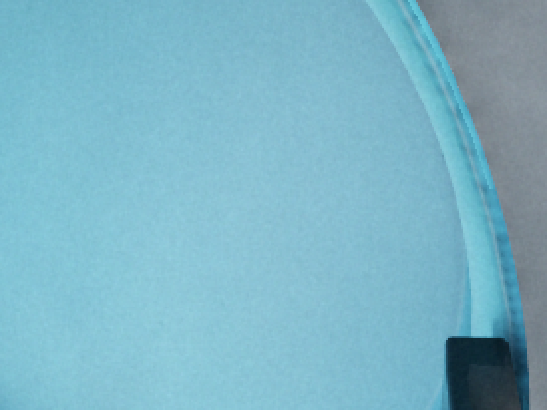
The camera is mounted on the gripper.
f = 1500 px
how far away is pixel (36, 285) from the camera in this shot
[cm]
27.9 cm
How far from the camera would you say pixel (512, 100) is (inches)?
9.0 in
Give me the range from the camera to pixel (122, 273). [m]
0.269 m
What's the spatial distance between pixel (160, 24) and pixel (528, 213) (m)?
0.069 m
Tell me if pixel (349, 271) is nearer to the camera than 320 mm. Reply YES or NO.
YES
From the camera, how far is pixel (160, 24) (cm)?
25.3 cm
